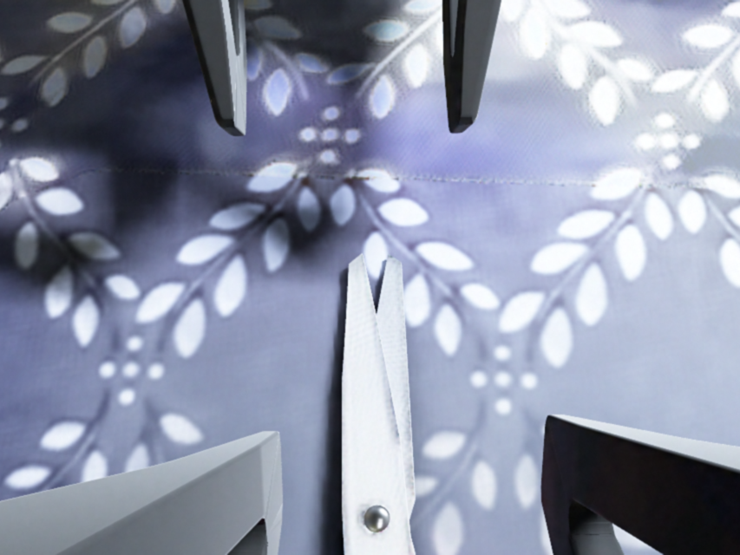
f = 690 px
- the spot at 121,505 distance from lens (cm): 5.2
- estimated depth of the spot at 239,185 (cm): 17.1
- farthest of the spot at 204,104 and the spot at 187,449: spot at 204,104
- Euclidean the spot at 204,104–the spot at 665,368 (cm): 12.8
